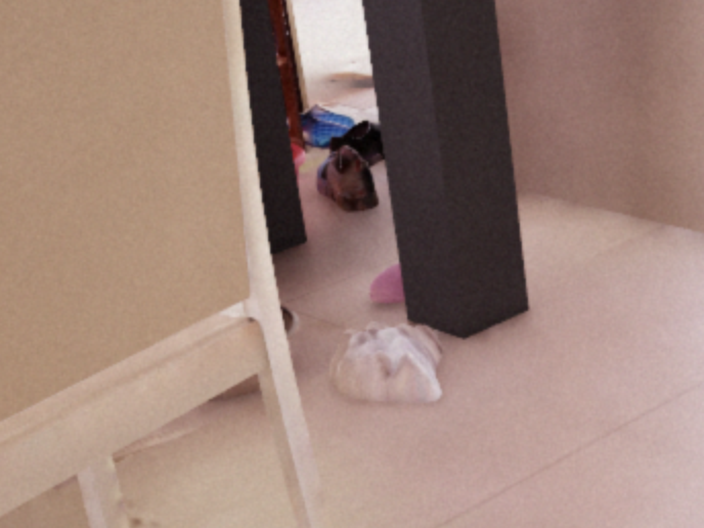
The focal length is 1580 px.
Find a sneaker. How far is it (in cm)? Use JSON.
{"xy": [355, 179], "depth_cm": 308.1}
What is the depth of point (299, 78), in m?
3.869
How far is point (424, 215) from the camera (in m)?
2.429
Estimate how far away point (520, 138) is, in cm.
309.2
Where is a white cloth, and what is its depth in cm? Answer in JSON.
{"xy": [377, 359], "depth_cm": 228.7}
